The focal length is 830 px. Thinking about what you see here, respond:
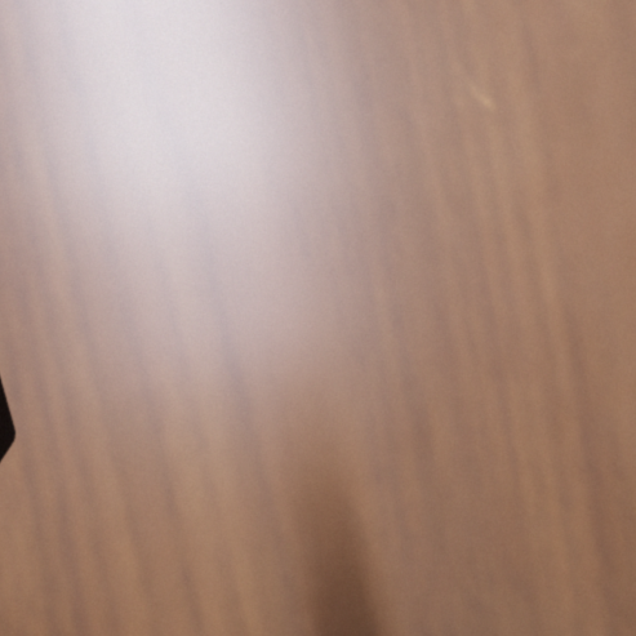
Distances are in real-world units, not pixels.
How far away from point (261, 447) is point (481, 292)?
0.05m

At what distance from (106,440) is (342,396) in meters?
0.05

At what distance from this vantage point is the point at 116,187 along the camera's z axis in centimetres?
17.0

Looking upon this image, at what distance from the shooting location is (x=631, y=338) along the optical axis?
6.31 inches

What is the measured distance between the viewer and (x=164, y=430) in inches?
6.58

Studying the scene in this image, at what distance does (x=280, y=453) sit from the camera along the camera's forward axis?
165 mm

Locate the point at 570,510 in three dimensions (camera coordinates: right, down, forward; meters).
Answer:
(0.050, 0.038, 0.160)

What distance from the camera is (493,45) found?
0.17 meters

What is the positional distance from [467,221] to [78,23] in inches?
3.45

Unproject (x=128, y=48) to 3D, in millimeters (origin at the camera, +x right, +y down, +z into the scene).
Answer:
(-38, -54, 171)

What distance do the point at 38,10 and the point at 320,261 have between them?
76mm

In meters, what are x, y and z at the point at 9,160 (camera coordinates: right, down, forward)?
(-0.061, -0.031, 0.172)

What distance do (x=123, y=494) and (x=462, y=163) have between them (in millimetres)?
95

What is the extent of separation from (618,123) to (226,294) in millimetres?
86

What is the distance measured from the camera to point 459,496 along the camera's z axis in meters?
0.16

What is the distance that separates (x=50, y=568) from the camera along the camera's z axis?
0.17 metres

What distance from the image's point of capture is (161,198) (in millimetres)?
169

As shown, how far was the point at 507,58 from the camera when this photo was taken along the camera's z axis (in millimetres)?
165
